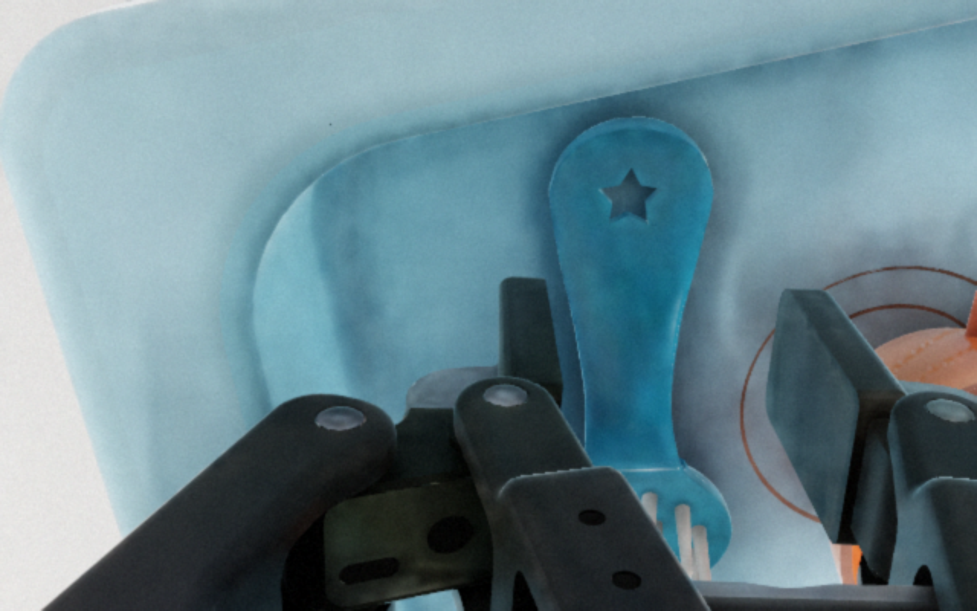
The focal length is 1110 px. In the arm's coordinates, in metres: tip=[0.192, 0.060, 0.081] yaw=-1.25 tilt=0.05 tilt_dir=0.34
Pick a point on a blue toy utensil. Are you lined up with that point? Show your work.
Blue toy utensil: at (606, 275)
Going straight down, the gripper lands at: (630, 268)
Error right in the picture ≈ -0.005 m
Error up in the picture ≈ -0.002 m
Picture right, in the arm's axes = (cos(yaw), sin(yaw)) = (cos(-1.25), sin(-1.25)) = (0.315, -0.949)
Picture up, in the arm's axes = (-sin(yaw), cos(yaw)) = (0.949, 0.315)
Move = error right * picture right + error up * picture up = -0.005 * (0.315, -0.949) + (-0.002) * (0.949, 0.315) = (-0.003, 0.004) m
Goal = tip + move = (0.192, 0.060) + (-0.003, 0.004) = (0.189, 0.064) m
Length of the move = sqrt((-0.003)^2 + 0.004^2) = 0.005 m
Lined up (within 0.02 m)? 0.005 < 0.02, so yes
